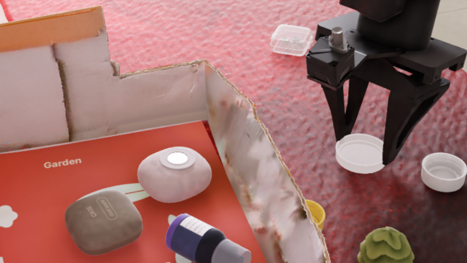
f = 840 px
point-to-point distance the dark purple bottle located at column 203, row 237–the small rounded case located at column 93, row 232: 3 in
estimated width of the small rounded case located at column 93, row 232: 2 in
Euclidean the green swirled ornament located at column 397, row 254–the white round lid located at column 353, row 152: 6 in
